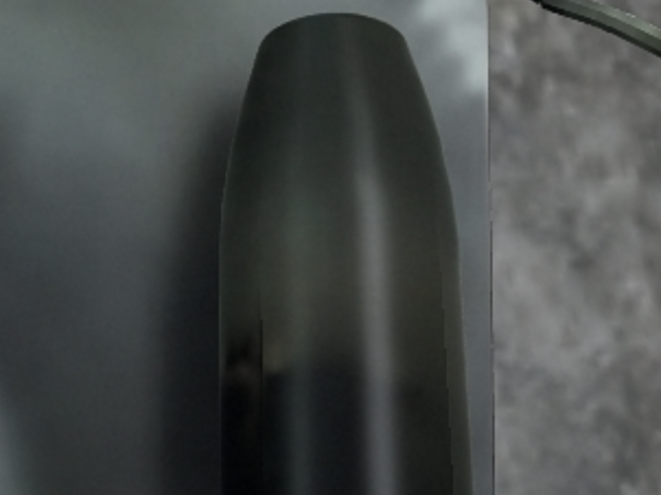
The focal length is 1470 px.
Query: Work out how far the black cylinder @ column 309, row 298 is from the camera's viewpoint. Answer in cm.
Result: about 21.7 cm
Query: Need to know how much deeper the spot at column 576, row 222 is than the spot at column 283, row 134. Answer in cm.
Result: about 109.7 cm
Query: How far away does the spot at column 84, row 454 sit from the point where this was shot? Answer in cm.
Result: about 24.3 cm
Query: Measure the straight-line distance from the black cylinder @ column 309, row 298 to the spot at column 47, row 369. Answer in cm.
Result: about 5.4 cm
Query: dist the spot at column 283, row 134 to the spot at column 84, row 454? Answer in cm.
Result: about 6.3 cm
